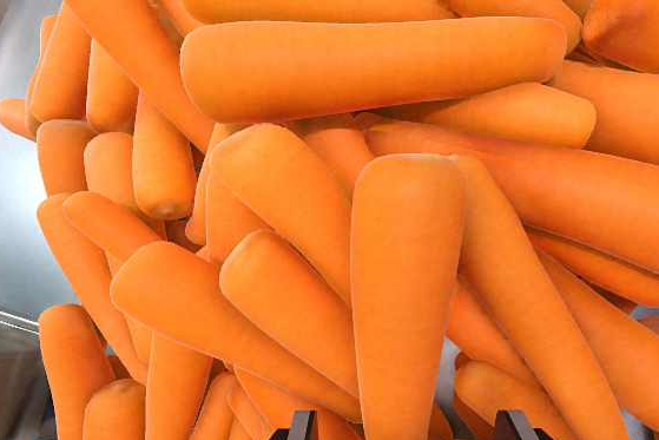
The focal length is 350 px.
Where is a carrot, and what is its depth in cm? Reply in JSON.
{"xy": [480, 56], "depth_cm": 15.2}
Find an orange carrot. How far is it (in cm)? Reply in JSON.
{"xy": [588, 191], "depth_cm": 14.5}
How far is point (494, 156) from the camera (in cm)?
16.1
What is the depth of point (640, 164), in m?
0.146
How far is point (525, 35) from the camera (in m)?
0.151
